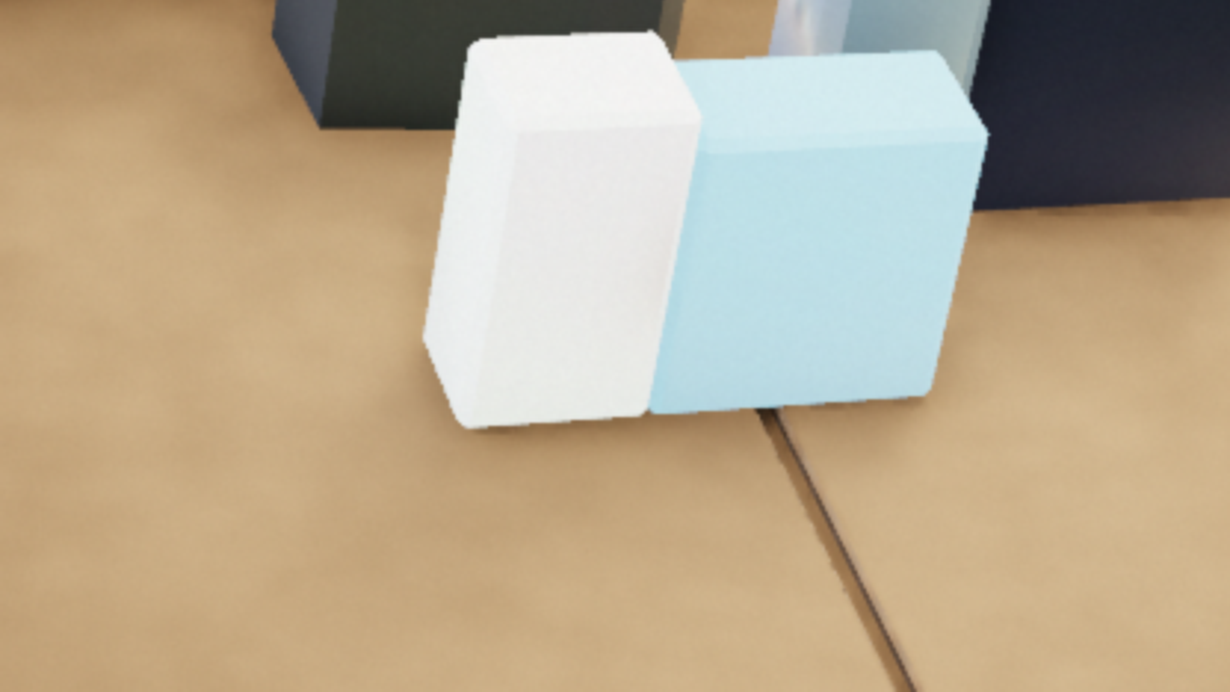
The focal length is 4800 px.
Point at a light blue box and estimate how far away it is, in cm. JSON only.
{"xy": [796, 238], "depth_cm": 92.0}
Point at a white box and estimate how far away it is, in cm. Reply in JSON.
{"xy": [548, 196], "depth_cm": 89.4}
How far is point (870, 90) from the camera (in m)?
0.927
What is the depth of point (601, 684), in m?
0.864
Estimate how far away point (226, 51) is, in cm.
101.4
